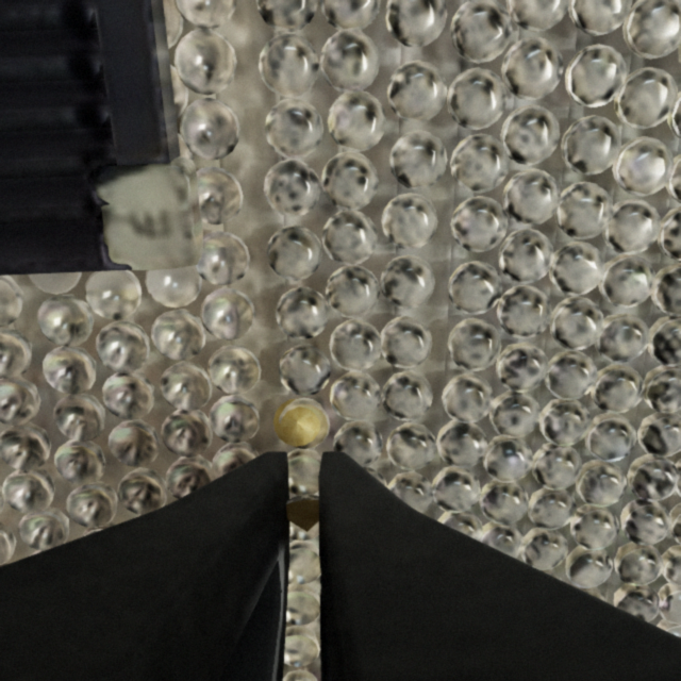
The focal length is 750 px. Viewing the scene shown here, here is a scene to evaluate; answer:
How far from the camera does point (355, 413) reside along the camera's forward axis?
0.10 m

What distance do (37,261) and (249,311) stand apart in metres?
0.03

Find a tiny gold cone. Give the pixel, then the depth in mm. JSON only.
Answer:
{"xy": [302, 420], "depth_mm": 99}

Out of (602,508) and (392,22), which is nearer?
(392,22)

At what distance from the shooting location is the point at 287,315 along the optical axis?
9.3cm

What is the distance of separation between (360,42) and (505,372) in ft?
0.14

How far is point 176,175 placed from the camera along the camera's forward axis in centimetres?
8.2

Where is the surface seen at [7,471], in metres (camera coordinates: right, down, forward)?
(-0.047, 0.019, 0.107)

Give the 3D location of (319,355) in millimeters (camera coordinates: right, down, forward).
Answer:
(-3, 2, 96)

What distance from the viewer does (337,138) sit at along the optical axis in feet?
0.28

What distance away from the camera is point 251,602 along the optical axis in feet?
0.21

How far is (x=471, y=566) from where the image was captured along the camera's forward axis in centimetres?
4.4

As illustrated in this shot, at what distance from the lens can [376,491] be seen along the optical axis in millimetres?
67

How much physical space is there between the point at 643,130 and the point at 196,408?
65 millimetres

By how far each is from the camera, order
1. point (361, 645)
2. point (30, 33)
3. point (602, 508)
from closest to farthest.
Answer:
point (361, 645)
point (30, 33)
point (602, 508)

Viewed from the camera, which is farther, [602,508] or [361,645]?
[602,508]

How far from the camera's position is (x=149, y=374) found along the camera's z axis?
10.1 centimetres

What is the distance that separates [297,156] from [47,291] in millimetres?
35
